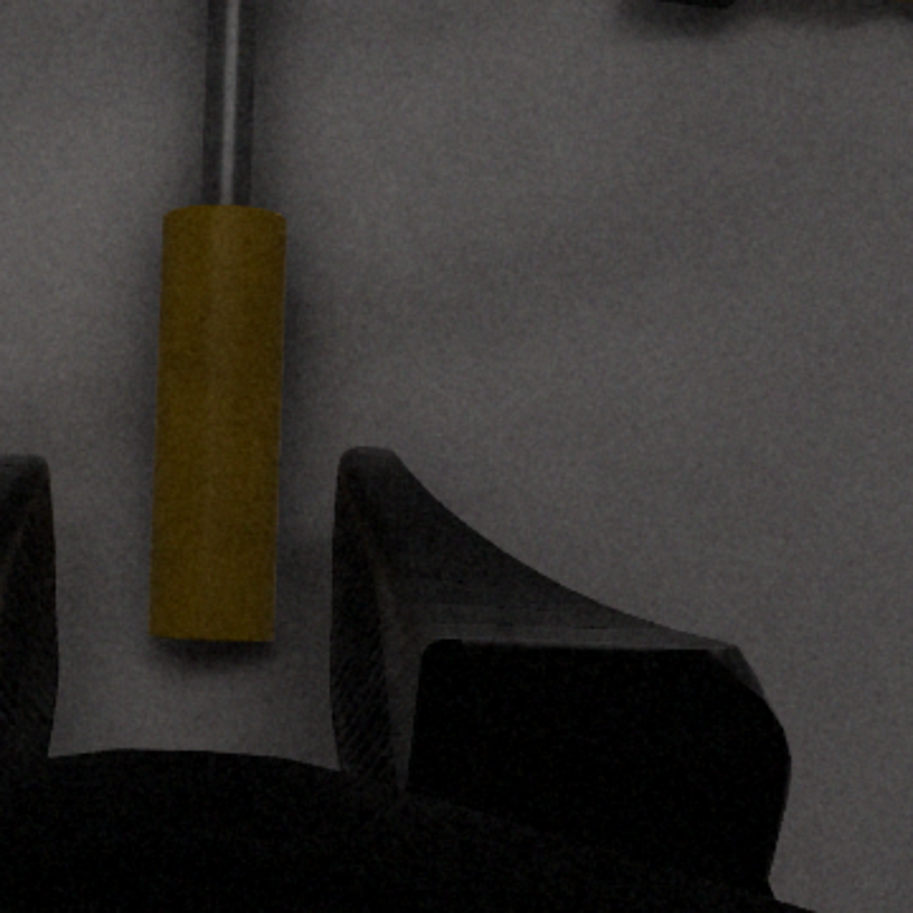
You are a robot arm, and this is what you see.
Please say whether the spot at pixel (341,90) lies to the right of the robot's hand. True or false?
true

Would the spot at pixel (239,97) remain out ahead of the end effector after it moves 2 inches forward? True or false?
false

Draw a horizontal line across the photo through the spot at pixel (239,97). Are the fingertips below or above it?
below

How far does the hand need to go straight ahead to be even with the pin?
0.8 inches

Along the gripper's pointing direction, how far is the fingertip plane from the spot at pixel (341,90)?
1.9 inches

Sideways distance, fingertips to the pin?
0.2 inches to the right

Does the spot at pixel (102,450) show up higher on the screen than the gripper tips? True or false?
true

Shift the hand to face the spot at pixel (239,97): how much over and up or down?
0.2 inches to the right, then 1.6 inches up

